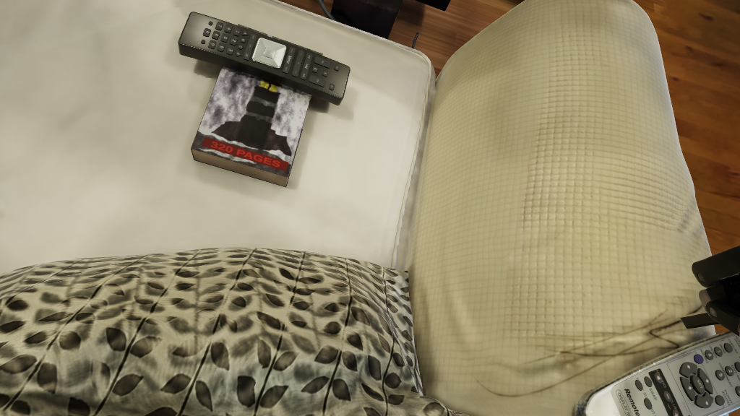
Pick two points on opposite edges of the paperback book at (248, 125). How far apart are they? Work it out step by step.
True span ≈ 10.6 cm
Opposite edges: (204, 112), (299, 140)
Span in the image = √((299 - 204)² + (140 - 112)²) = 99 px
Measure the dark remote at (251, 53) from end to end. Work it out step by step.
True span ≈ 18.7 cm
Opposite edges: (182, 31), (346, 84)
Span in the image = √((346 - 182)² + (84 - 31)²) = 172 px
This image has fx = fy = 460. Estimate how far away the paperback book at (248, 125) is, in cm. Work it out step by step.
Distance = focal length · true span / span in the image = 460 · 10.6 / 99 = 49.3 cm
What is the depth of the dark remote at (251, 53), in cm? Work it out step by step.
Distance = focal length · true span / span in the image = 460 · 18.7 / 172 = 50.0 cm
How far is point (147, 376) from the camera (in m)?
0.303
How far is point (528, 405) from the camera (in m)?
0.347
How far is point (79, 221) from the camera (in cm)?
45.7
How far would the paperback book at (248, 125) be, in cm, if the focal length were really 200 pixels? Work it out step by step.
Distance = focal length · true span / span in the image = 200 · 10.6 / 99 = 21.4 cm
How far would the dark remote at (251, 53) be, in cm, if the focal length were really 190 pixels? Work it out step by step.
Distance = focal length · true span / span in the image = 190 · 18.7 / 172 = 20.7 cm
